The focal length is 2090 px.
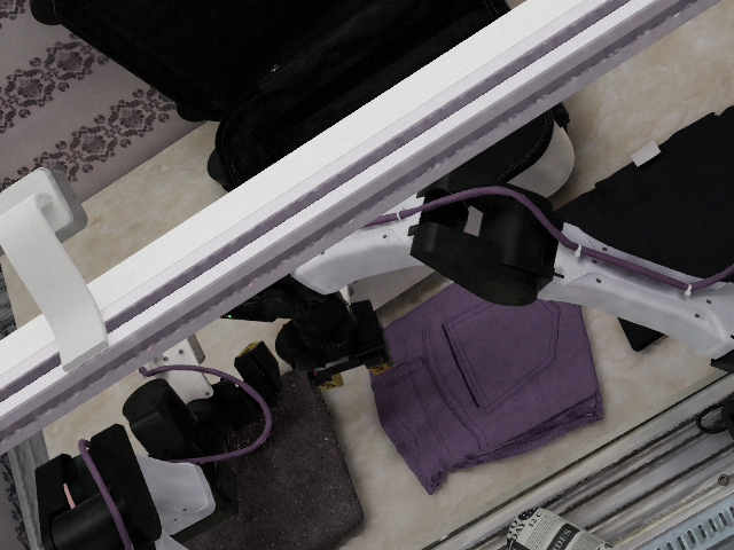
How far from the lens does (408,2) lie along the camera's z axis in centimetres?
243.0

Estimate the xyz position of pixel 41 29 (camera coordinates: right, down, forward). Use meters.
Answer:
(-0.383, -0.290, 2.461)

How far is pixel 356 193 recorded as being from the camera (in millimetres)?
1179

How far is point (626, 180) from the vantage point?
7.413ft

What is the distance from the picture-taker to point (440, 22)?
8.106 ft

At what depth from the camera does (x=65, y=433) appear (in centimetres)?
251.3

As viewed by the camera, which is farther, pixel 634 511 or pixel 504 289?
pixel 634 511

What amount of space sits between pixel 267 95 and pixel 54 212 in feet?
3.998

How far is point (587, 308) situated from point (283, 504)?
1.284 feet

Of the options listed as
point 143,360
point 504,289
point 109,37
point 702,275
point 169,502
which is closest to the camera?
point 143,360

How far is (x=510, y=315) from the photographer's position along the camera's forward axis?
226.2cm

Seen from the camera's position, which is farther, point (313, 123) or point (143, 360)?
point (313, 123)

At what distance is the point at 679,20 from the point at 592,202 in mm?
1122

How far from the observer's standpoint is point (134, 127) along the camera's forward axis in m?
2.621

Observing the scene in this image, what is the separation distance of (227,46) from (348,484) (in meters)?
0.550

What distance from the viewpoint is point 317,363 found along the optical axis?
7.089ft

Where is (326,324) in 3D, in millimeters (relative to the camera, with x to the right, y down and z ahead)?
(-41, 50, 2101)

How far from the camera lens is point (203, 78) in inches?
97.24

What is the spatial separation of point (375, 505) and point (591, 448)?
248 millimetres

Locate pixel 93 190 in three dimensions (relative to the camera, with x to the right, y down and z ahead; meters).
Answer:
(-0.351, -0.108, 2.679)

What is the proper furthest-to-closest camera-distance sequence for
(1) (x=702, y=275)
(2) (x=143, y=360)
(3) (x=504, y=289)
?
(1) (x=702, y=275)
(3) (x=504, y=289)
(2) (x=143, y=360)

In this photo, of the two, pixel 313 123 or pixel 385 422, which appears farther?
pixel 313 123

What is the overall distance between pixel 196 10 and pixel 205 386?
0.449m
